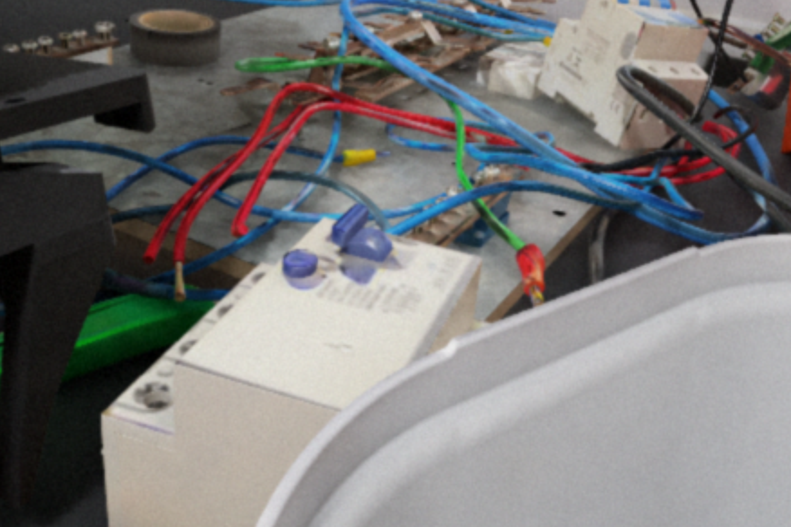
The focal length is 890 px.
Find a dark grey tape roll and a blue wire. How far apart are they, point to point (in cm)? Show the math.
Dark grey tape roll: pixel (195, 35), depth ≈ 51.0 cm
Blue wire: pixel (614, 183), depth ≈ 27.2 cm
Offset across the image ≈ 22.7 cm
Depth offset = 51.0 − 27.2 = 23.8 cm
Straight-line distance = √(offset across the image² + depth offset²) = √(22.7² + 23.8²) = 32.9 cm
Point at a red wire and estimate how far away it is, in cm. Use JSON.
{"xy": [286, 139], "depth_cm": 37.4}
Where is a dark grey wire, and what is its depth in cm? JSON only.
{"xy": [717, 154], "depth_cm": 36.6}
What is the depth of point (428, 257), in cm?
24.0
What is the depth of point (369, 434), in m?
0.126
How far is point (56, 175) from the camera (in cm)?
18.2
